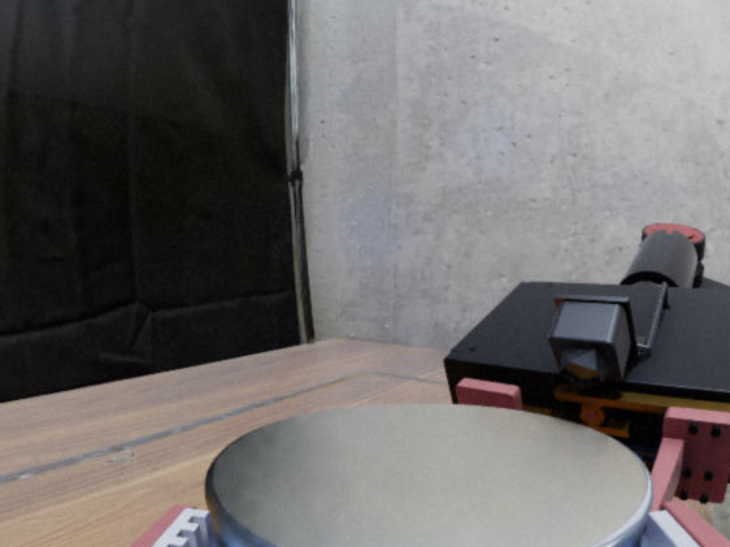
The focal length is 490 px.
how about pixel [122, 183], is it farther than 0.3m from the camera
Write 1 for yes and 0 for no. 1
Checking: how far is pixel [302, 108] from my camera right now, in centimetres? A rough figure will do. Pixel [302, 108] sits about 114cm away.
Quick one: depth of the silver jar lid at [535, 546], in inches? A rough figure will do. That's 2in.
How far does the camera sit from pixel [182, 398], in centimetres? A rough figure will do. It's 58cm away.
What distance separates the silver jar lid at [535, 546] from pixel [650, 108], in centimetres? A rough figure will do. It's about 82cm.
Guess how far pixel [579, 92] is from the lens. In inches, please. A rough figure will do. Depth: 29in.
